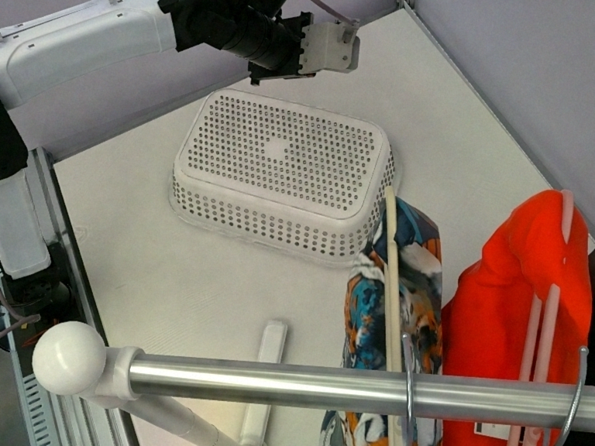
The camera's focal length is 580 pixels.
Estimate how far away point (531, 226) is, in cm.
37.6
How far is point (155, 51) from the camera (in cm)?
59.8
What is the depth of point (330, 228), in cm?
82.5
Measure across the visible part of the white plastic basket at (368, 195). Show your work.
Real size ≈ 23.3 cm
Edges: (264, 246), (307, 104)
Size in the image = √((307 − 264)² + (246 − 104)²) = 148 px
